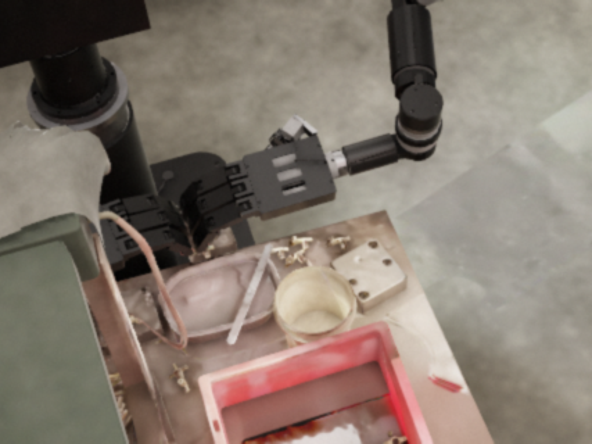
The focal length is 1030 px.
- the depth at the cable at (146, 247)?
- about 4.7 feet
- I'd like the distance from the camera to the long flat grey strip at (266, 254).
- about 5.8 feet
- I'd like to know which is nearer the camera: the surface at (361, 176) or the block at (377, 267).
- the block at (377, 267)
- Less than 23 feet between the lens and the surface at (548, 122)?
- yes
- Are the camera and the surface at (289, 224) separated by more than 20 feet?
- no
